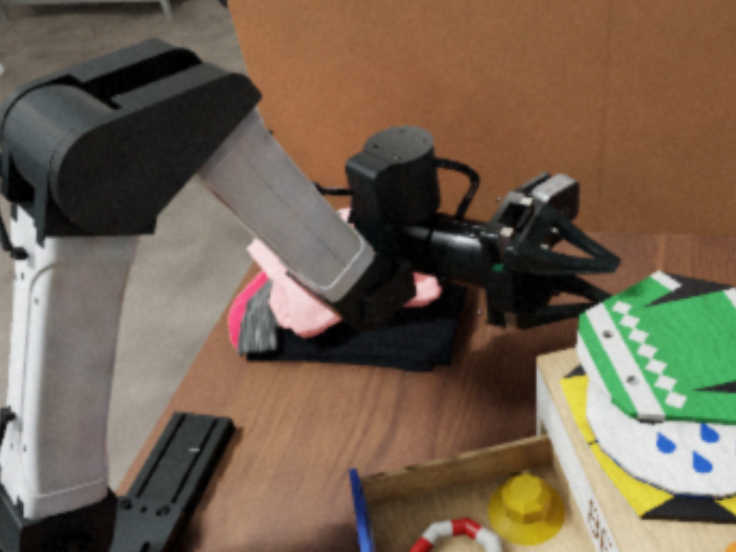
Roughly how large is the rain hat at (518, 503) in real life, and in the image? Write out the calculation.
Physical span ~ 5.6 cm
Endpoints: (500, 485), (551, 536)
Span in the image = sqrt((551 - 500)**2 + (536 - 485)**2) = 72 px
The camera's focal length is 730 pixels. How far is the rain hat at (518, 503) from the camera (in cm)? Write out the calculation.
Distance from the camera = focal length * physical span / span in the image = 730 * 5.6 / 72 = 56.8 cm
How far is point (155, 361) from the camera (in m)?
1.88
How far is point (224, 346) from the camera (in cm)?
81.5
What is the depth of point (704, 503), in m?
0.45
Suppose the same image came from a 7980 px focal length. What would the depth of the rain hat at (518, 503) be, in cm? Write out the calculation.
Distance from the camera = focal length * physical span / span in the image = 7980 * 5.6 / 72 = 620.7 cm
